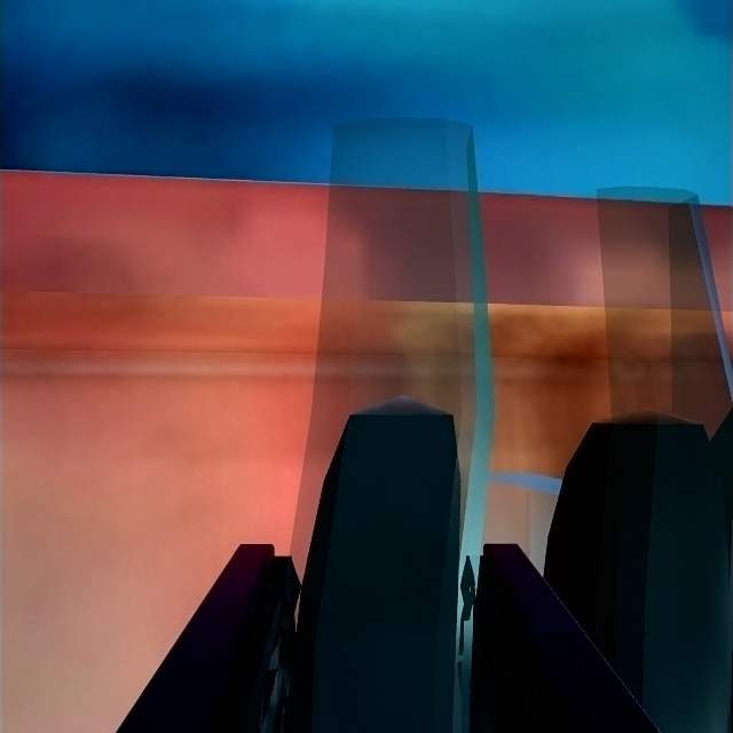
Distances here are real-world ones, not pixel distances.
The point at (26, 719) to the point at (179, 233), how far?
0.085 meters
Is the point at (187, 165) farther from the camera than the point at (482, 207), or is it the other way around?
the point at (187, 165)
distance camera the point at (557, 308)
0.140 meters
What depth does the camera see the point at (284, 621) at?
0.077 meters
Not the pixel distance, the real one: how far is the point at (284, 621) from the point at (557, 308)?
0.081 meters
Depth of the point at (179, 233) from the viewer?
0.128 meters
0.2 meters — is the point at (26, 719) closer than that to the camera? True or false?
true
